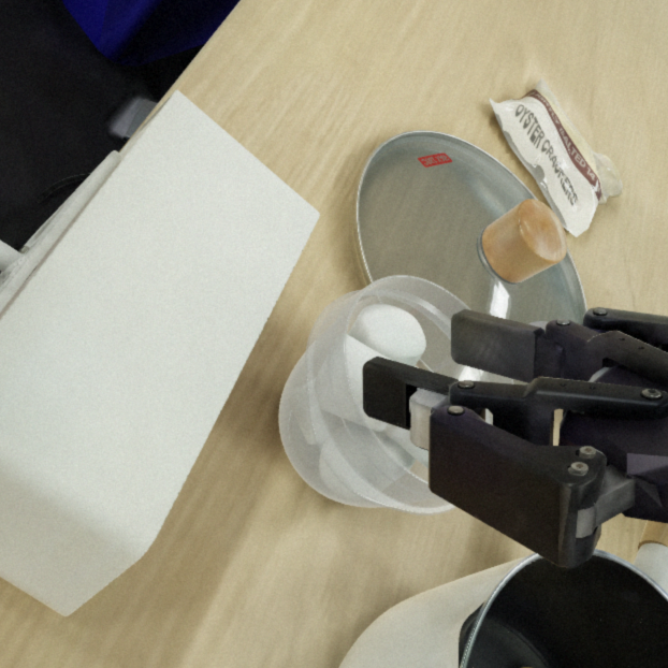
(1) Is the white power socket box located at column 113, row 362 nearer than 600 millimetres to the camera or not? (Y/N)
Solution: Y
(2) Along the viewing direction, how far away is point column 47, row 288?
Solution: Approx. 309 millimetres
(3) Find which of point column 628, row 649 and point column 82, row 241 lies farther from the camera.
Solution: Point column 628, row 649
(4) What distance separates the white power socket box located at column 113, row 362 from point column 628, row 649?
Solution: Approx. 257 millimetres
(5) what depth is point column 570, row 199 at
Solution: Approx. 611 millimetres
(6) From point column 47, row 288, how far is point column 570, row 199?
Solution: Approx. 389 millimetres
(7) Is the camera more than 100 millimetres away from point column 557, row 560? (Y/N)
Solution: Y
